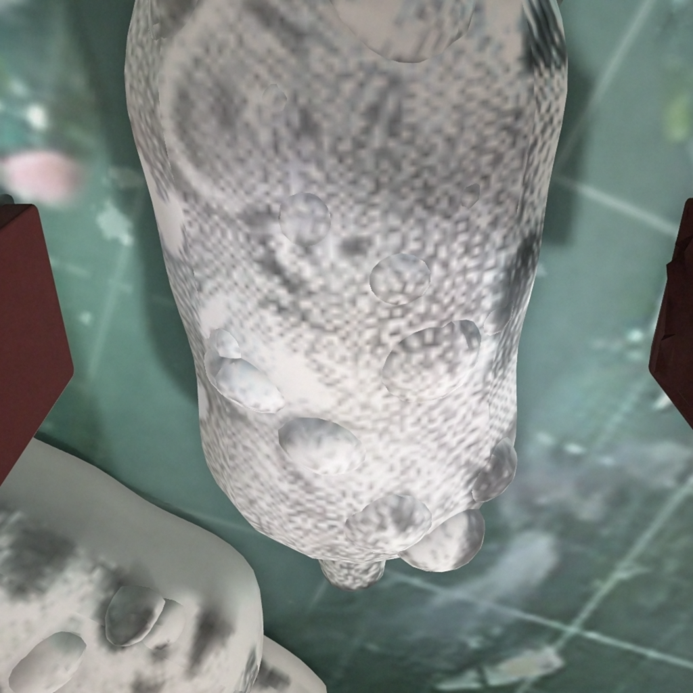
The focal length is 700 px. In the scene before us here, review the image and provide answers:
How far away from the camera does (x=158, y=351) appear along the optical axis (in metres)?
0.105

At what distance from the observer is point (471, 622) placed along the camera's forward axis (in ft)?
0.440

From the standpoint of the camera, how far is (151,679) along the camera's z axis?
0.103m

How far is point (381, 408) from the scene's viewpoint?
0.241ft

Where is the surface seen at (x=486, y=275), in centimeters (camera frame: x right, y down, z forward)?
(1.4, -0.7, 6.9)

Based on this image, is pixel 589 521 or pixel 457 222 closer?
pixel 457 222

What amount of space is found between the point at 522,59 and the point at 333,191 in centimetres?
2.0

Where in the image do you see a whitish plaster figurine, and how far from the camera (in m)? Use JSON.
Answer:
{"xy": [279, 177], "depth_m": 0.060}

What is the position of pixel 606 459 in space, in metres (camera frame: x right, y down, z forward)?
(0.043, 0.019, 0.115)

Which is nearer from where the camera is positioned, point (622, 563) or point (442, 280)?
point (442, 280)

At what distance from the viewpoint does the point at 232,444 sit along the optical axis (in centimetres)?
8.2

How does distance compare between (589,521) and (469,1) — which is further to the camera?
(589,521)

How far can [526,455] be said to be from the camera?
0.115 m

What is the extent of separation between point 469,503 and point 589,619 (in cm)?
6.7

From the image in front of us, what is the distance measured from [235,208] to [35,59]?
4.2 cm

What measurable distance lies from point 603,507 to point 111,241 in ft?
0.298

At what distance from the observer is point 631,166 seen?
0.092 metres

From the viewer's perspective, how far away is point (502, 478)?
3.34 inches
